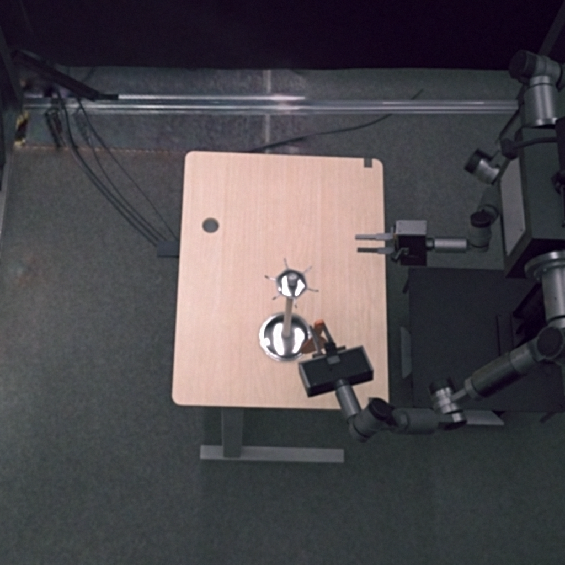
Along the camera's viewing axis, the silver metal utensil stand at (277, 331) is 2.62m out.
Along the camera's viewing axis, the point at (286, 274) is 2.28m out.
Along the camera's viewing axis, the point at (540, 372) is 3.06m out.
